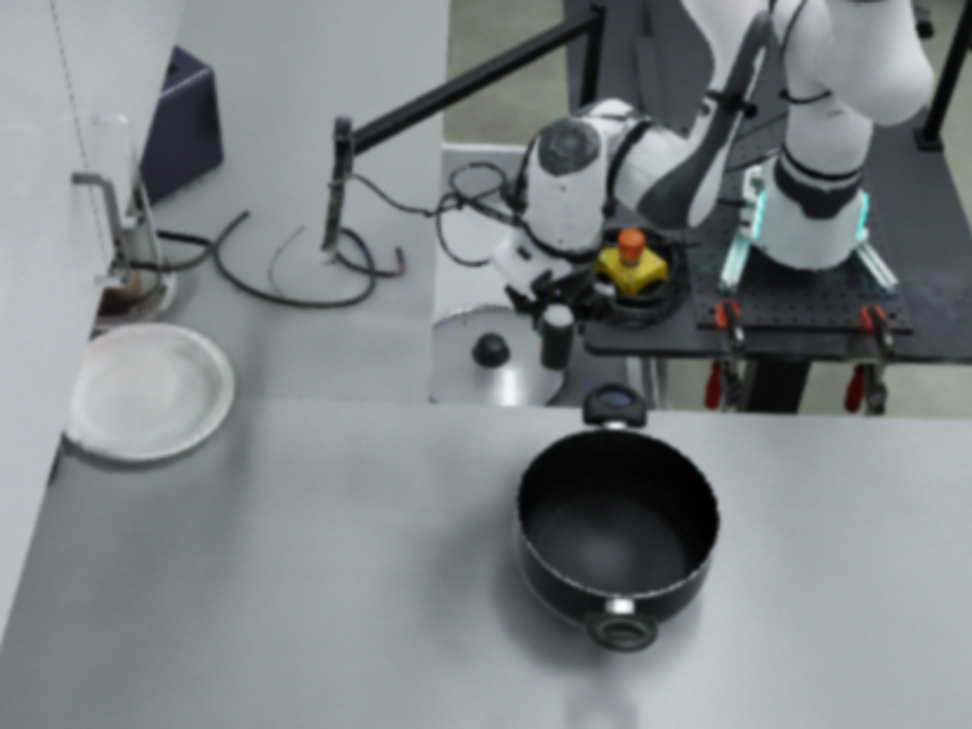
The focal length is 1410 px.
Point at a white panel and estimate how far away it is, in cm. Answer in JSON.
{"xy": [109, 1], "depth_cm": 134.5}
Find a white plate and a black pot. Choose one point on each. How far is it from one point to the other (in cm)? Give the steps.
White plate: pixel (192, 383), depth ≈ 192.0 cm
Black pot: pixel (583, 503), depth ≈ 179.9 cm
Difference across the image ≈ 54.4 cm
Depth difference = 192.0 - 179.9 = 12.1 cm
Distance = √(difference across the image² + depth difference²) = √(54.4² + 12.1²) = 55.7 cm
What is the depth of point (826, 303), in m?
2.00
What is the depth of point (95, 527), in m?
1.75
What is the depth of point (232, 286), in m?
2.06
